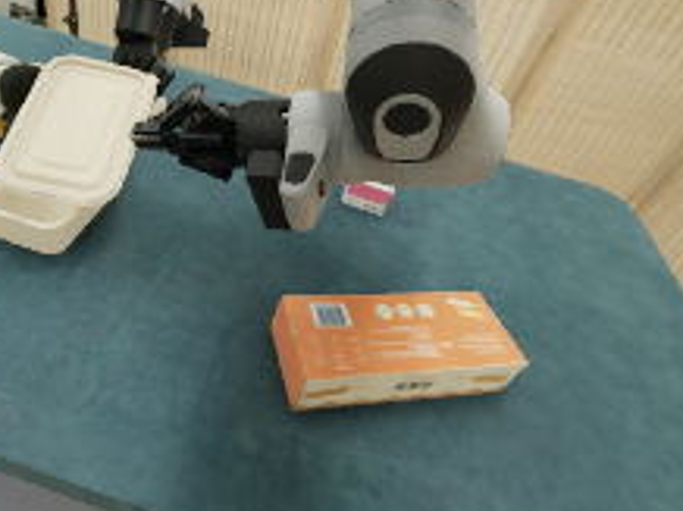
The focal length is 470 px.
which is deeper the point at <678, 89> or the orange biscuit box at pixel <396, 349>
The point at <678, 89>
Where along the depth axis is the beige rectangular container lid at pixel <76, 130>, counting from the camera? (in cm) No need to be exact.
Roughly 43cm
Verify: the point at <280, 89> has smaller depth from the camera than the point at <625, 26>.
Nope
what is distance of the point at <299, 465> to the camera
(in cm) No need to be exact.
Roughly 41cm
